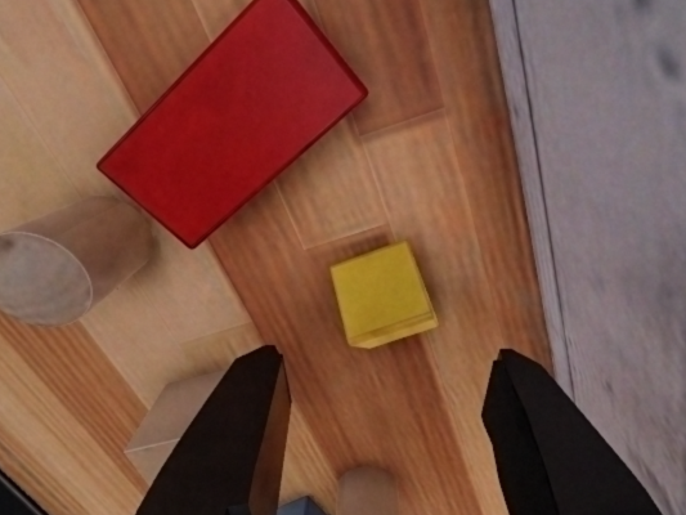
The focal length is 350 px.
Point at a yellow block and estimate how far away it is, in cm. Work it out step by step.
Pixel: (381, 281)
Edge pixels: (366, 253), (395, 339)
Apparent size = sqrt((395 - 366)^2 + (339 - 253)^2) = 91 px
Actual size ≈ 3.3 cm
Distance = focal length * actual size / apparent size = 350 * 3.3 / 91 = 12.7 cm
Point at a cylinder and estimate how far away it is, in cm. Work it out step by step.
Pixel: (74, 271)
Edge pixels: (46, 213), (87, 311)
Apparent size = sqrt((87 - 46)^2 + (311 - 213)^2) = 106 px
Actual size ≈ 2.9 cm
Distance = focal length * actual size / apparent size = 350 * 2.9 / 106 = 9.6 cm
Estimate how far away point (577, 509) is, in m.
0.056
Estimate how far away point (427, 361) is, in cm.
14.3
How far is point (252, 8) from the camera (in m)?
0.071
